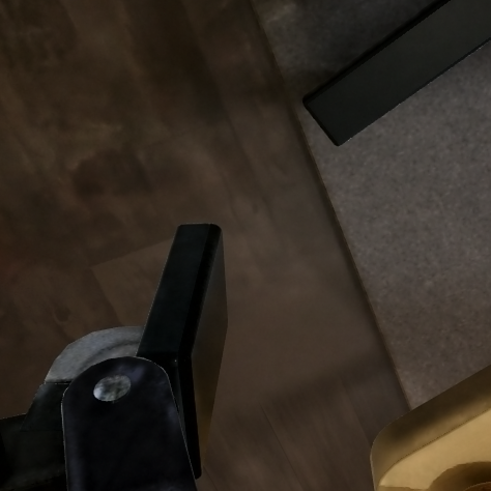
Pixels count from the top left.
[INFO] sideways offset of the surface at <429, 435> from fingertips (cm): right 3.7
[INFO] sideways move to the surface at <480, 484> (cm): right 5.7
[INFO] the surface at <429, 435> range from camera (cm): 29.6
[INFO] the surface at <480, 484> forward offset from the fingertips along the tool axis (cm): 9.8
